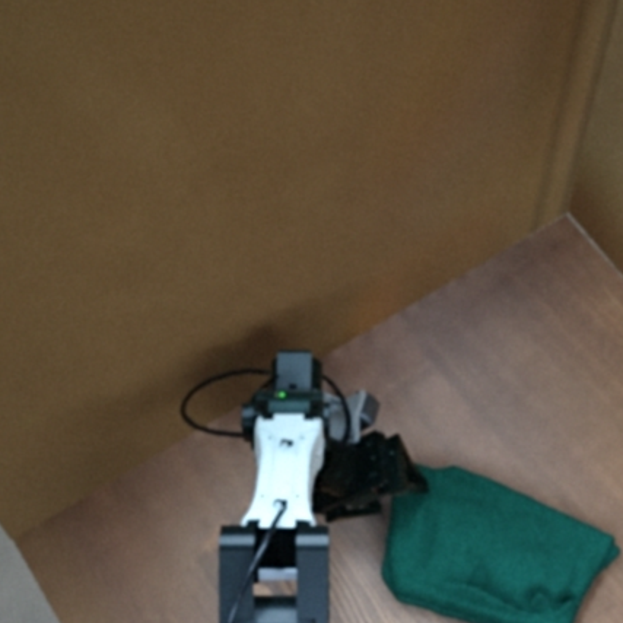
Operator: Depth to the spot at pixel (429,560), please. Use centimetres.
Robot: ~136 cm
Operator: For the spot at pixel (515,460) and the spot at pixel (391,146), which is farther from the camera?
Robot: the spot at pixel (515,460)
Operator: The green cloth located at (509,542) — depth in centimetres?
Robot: ~136 cm
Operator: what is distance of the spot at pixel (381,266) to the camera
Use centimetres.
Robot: ~146 cm
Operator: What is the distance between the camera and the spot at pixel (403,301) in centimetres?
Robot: ~156 cm
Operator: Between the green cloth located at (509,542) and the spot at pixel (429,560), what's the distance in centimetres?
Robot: ~9 cm
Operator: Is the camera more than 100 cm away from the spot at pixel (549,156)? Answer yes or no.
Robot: yes
